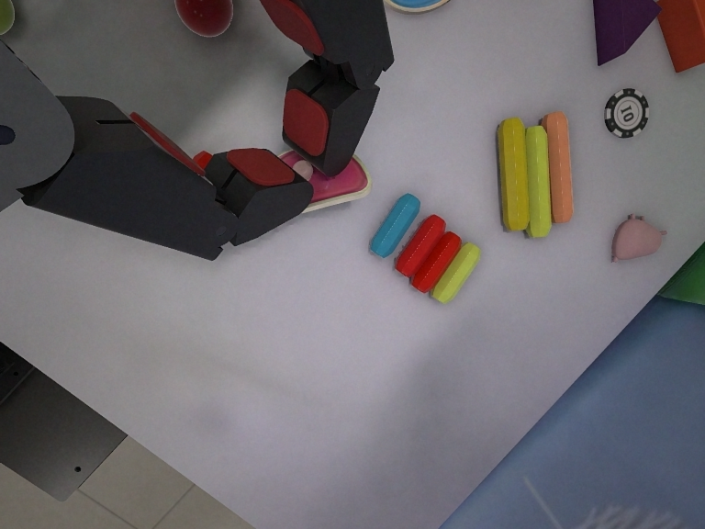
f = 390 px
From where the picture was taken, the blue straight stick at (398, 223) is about 28.7cm away.
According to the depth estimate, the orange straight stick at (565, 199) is 30.4cm from the camera.
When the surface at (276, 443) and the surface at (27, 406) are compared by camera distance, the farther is the surface at (27, 406).
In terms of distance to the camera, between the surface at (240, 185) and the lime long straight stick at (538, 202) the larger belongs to the lime long straight stick at (538, 202).
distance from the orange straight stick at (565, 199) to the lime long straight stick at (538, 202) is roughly 2.2cm
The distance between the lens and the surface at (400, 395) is 32.4cm.
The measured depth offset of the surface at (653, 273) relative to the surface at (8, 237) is 7.5cm.
